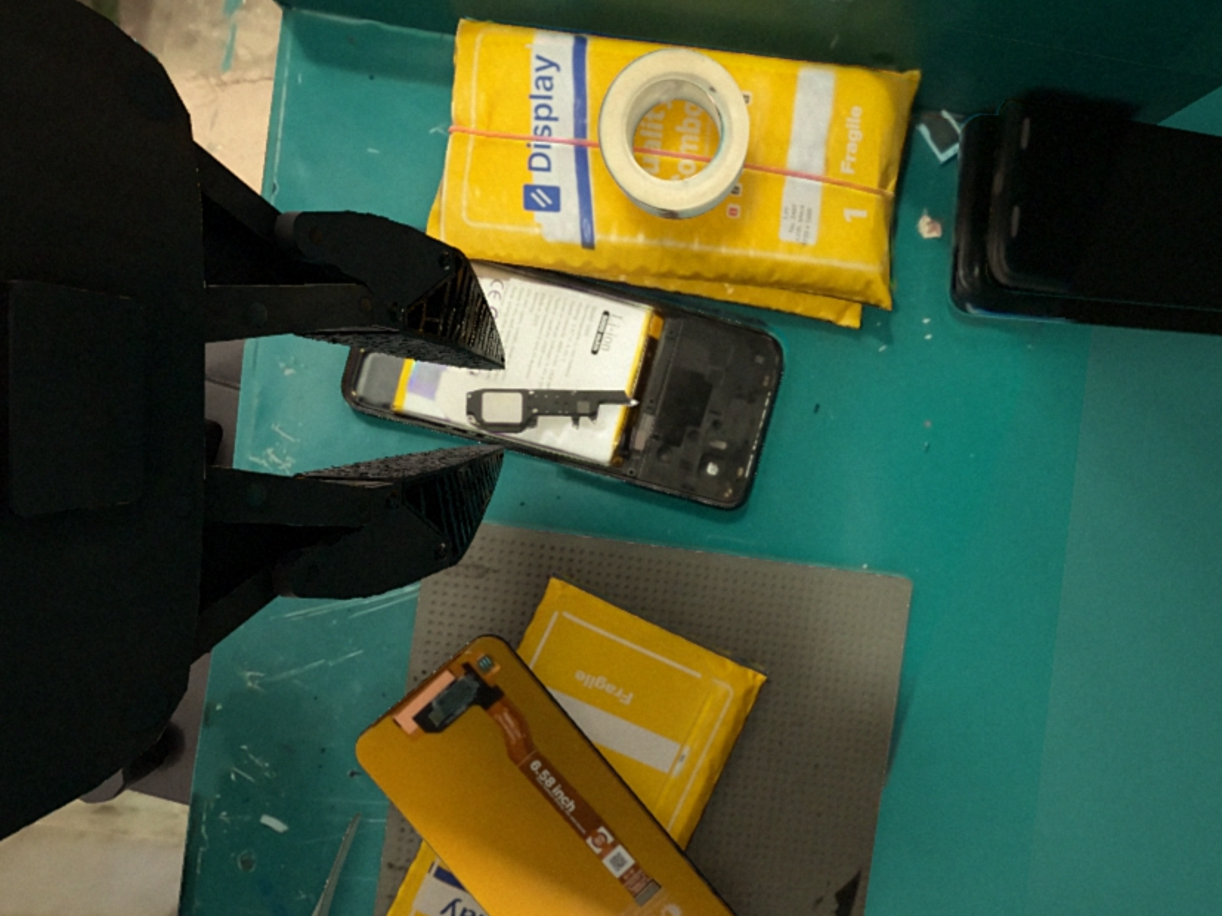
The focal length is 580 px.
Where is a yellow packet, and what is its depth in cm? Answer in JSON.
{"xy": [658, 745], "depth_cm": 22.7}
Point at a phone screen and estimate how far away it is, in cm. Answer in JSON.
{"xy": [606, 896], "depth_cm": 22.2}
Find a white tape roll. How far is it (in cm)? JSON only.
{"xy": [678, 65], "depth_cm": 18.3}
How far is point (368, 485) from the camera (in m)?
0.121
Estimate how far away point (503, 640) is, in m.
0.222
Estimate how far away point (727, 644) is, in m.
0.234
